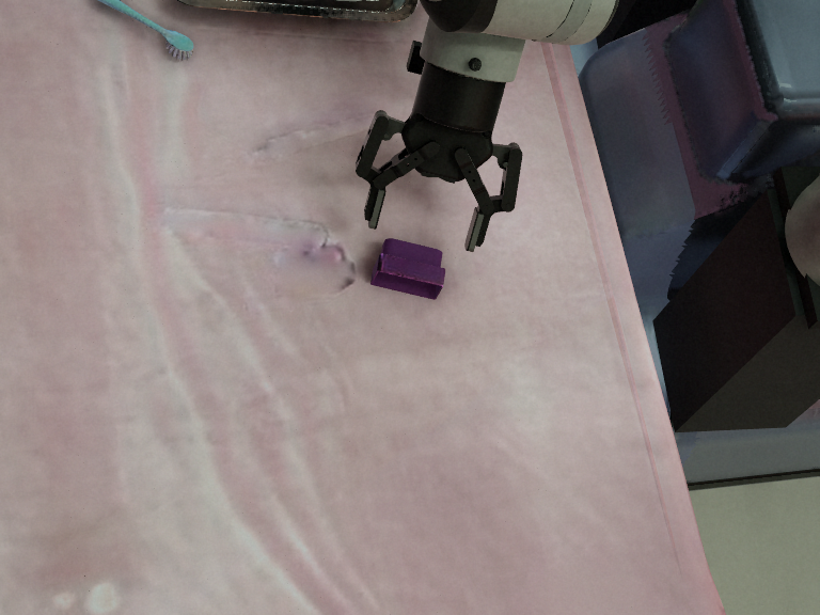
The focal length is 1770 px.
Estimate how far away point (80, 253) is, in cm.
159.0
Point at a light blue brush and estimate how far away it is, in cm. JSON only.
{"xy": [179, 48], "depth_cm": 168.6}
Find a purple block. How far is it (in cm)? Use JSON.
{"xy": [410, 277], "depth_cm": 162.1}
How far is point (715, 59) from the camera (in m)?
1.905
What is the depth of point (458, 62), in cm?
153.1
